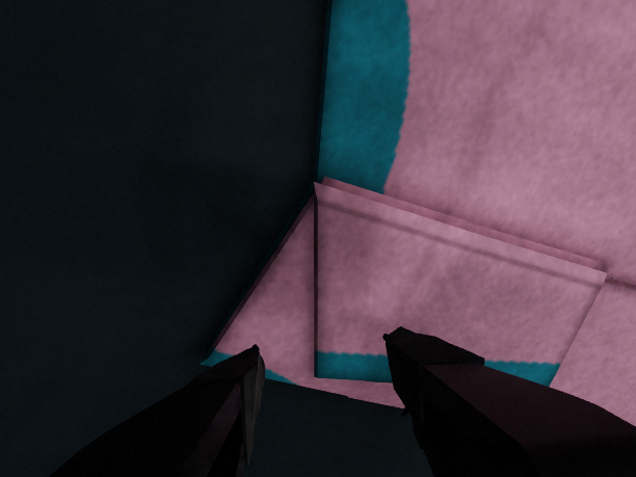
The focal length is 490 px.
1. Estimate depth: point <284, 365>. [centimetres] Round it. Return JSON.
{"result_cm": 20}
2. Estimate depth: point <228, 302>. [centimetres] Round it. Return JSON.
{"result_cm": 19}
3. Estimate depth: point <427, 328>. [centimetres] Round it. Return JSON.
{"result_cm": 19}
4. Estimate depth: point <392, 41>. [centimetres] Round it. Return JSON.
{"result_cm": 15}
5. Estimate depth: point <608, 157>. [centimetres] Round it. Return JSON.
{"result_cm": 17}
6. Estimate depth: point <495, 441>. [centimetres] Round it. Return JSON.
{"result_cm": 8}
